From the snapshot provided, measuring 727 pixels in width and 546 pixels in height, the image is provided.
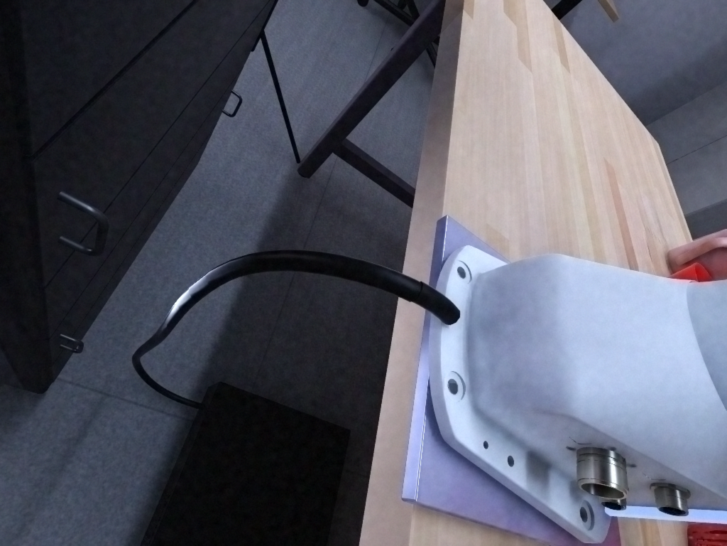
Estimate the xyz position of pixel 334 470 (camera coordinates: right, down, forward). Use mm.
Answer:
(-70, 468, 907)

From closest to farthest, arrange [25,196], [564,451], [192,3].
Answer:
[25,196] → [564,451] → [192,3]

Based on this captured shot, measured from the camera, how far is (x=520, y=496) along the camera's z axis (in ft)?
0.754

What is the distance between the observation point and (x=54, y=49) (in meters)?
0.136

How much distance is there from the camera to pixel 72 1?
130 mm

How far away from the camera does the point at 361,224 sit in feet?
4.539

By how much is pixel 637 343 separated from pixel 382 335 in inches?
42.47

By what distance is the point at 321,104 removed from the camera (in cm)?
148.9

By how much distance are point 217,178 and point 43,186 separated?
97.5 centimetres

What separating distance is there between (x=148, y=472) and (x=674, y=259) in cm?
106.8

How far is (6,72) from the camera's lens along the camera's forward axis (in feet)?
0.413

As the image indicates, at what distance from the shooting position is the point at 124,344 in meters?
0.825

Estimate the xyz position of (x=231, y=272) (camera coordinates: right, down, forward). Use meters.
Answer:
(-0.085, 0.000, 0.246)

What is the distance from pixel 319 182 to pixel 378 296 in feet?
1.461

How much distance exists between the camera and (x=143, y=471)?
2.517 feet

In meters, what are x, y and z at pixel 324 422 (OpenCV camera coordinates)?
(-0.096, 0.365, 0.935)

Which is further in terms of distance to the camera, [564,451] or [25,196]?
[564,451]

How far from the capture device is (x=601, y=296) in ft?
0.693

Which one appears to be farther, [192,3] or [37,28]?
[192,3]

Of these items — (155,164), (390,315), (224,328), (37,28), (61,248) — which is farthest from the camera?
(390,315)

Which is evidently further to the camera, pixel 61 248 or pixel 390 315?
pixel 390 315

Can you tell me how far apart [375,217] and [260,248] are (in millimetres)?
499

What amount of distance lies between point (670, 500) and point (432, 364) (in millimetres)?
141
